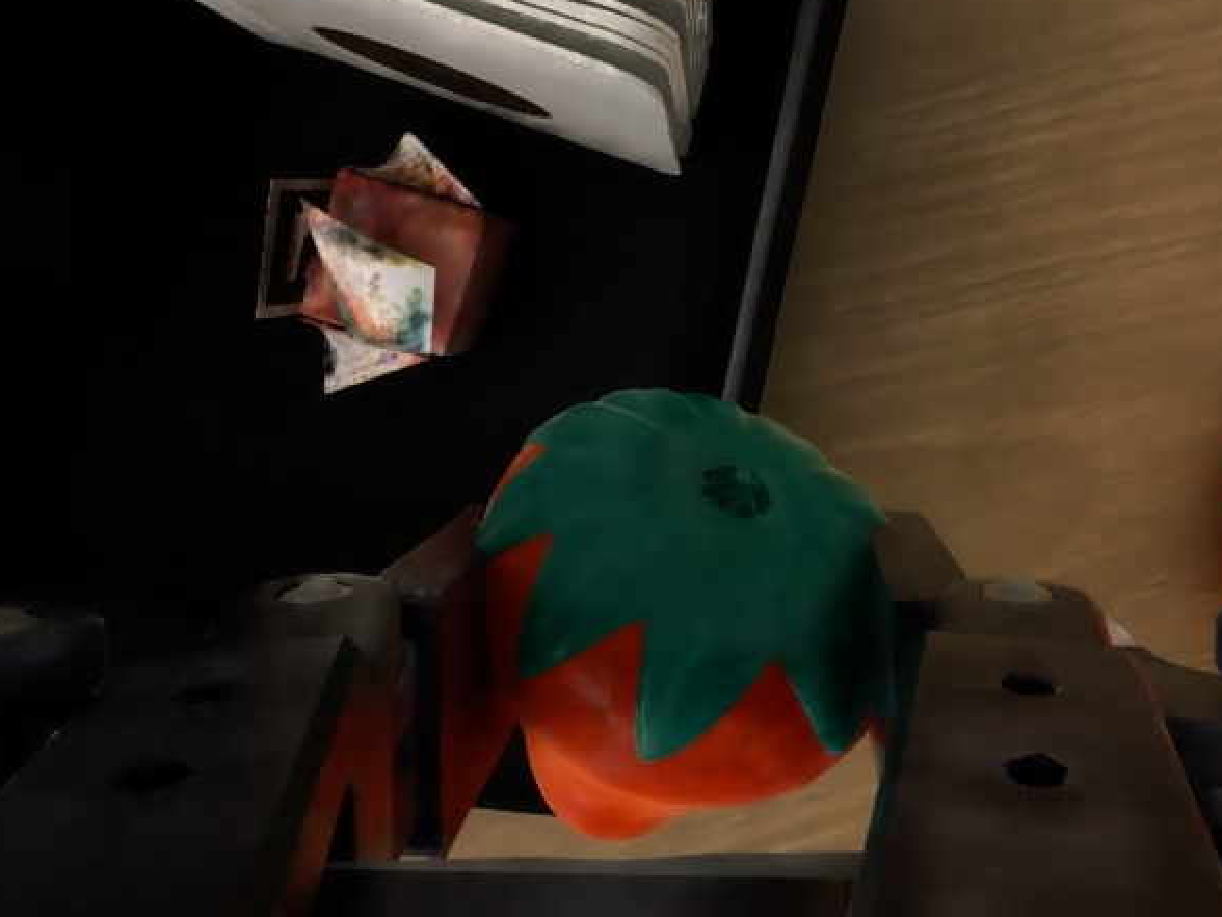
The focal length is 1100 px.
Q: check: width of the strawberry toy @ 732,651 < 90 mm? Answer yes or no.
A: Yes
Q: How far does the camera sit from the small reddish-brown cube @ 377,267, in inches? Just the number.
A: 7.6
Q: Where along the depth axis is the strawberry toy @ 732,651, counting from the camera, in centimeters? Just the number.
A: 9.3
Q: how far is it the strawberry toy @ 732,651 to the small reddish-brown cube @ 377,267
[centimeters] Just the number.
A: 12.5
